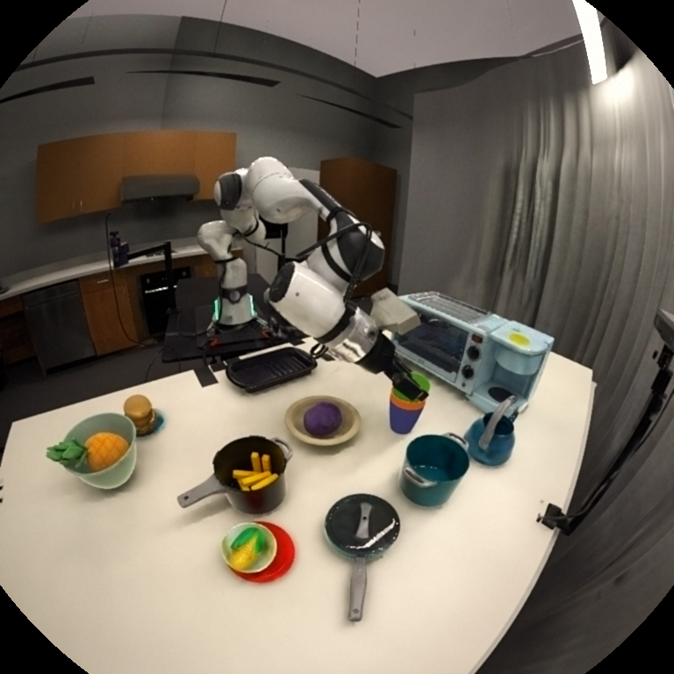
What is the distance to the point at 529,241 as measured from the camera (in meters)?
1.77

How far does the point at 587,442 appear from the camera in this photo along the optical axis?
0.94 m

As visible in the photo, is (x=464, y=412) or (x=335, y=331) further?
(x=464, y=412)

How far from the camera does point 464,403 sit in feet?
2.32

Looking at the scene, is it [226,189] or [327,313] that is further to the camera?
[226,189]

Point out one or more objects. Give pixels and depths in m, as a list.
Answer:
- orange pineapple plush [111, 447]: 0.372 m
- teal pot [435, 464]: 0.502 m
- teal kettle [492, 434]: 0.479 m
- black baking tray [276, 372]: 0.795 m
- frying pan [357, 596]: 0.261 m
- black saucepan [241, 459]: 0.459 m

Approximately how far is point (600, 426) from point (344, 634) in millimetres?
1320

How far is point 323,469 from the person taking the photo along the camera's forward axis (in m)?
0.50

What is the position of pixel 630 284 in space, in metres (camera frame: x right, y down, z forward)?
(1.376, -0.245, 0.832)

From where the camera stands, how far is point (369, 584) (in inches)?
11.68

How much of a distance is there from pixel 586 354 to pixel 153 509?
1.91 m

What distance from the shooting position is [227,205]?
641 mm

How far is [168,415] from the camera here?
0.58 metres

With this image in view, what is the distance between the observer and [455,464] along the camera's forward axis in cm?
46.5

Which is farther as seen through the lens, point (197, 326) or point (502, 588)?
point (197, 326)

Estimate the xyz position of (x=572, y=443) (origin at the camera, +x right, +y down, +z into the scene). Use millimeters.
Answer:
(606, 274, 531)

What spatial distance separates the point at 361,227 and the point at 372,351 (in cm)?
20.3

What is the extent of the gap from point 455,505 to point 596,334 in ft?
4.68
